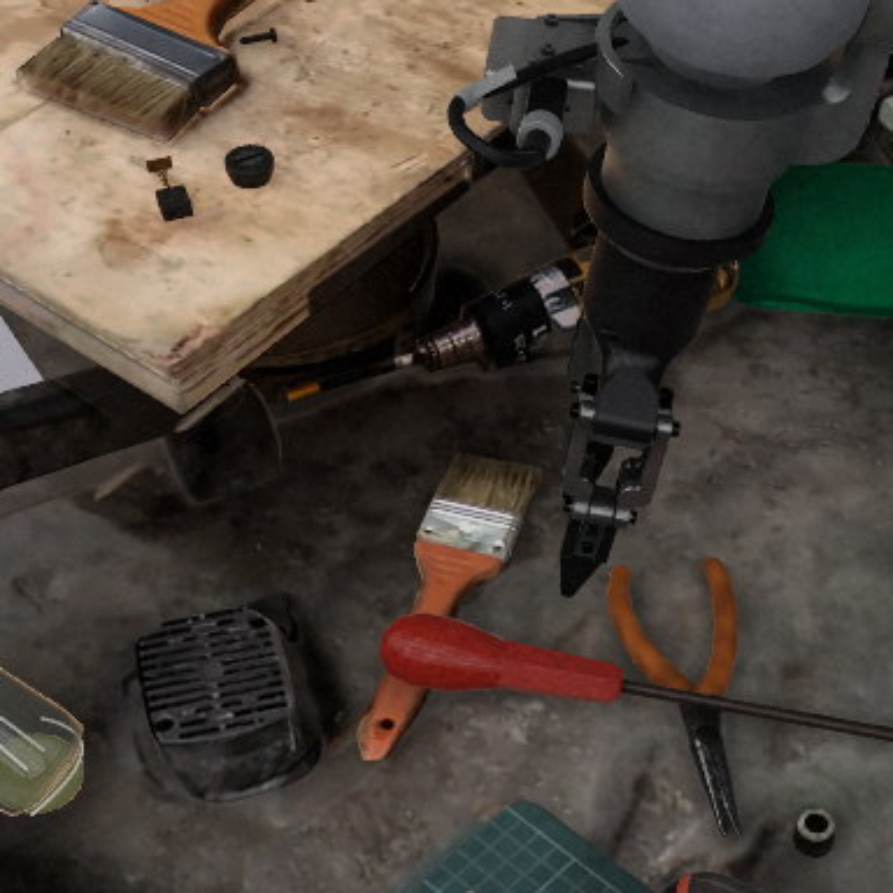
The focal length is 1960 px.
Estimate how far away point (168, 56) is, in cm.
97.7
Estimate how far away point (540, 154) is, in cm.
64.9
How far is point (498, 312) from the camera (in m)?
1.068
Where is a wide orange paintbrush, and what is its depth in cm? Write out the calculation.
Pixel: (147, 87)
Opposite edges: (16, 72), (239, 72)
Apparent span = 239 - 16 = 223 px
Physical span ≈ 11.0 cm
Distance from the camera = focal length × physical span / apparent span = 1960 × 11.0 / 223 = 96.7 cm
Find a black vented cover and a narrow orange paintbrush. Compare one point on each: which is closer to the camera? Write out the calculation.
Black vented cover: at (208, 703), depth ≈ 88.8 cm
Narrow orange paintbrush: at (459, 524), depth ≈ 100.0 cm
Comparison: 88.8 < 100.0
Closer to the camera: black vented cover
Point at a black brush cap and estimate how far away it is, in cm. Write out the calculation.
Pixel: (256, 168)
Opposite edges: (226, 166), (273, 166)
Apparent span = 273 - 226 = 47 px
Physical span ≈ 2.2 cm
Distance from the camera = focal length × physical span / apparent span = 1960 × 2.2 / 47 = 91.7 cm
